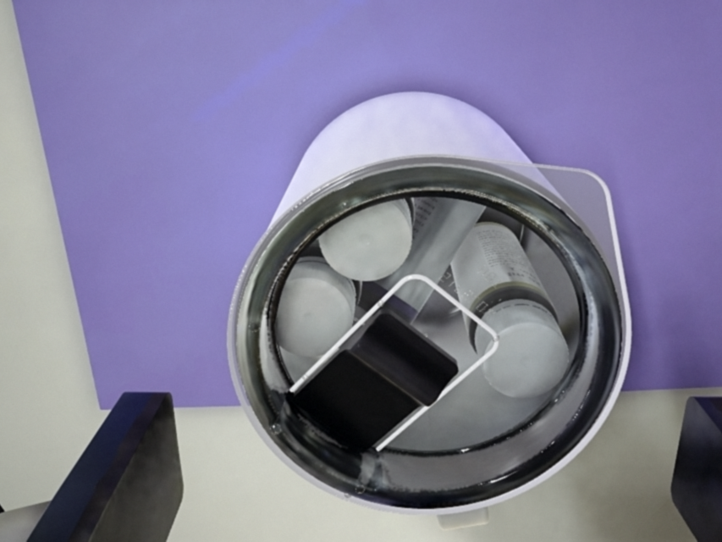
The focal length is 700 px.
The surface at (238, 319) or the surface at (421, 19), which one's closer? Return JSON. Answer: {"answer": "surface at (238, 319)"}
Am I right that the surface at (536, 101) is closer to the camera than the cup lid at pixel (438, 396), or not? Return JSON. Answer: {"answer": false}
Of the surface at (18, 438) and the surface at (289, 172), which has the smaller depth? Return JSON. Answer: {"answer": "surface at (289, 172)"}
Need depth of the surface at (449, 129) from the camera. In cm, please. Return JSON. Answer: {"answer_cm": 16.5}
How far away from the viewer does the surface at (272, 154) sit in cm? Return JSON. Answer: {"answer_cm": 23.7}
